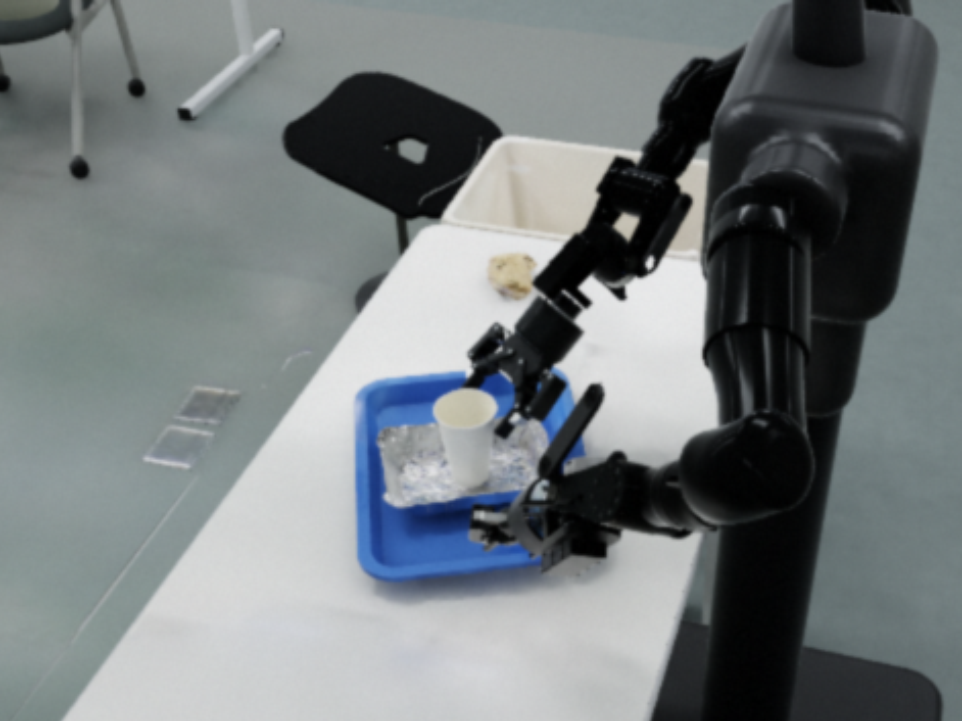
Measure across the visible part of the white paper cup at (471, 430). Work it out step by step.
Actual size ≈ 12.0 cm
Edge pixels: (459, 390), (486, 479)
Apparent size = √((486 − 459)² + (479 − 390)²) = 93 px
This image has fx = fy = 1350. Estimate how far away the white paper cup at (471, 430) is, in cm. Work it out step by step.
Distance = focal length × actual size ÷ apparent size = 1350 × 12.0 ÷ 93 = 174.2 cm
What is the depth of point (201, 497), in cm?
280.6
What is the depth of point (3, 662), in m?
2.452
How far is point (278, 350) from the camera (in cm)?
321.6
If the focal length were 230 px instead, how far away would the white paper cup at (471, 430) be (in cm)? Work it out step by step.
Distance = focal length × actual size ÷ apparent size = 230 × 12.0 ÷ 93 = 29.7 cm
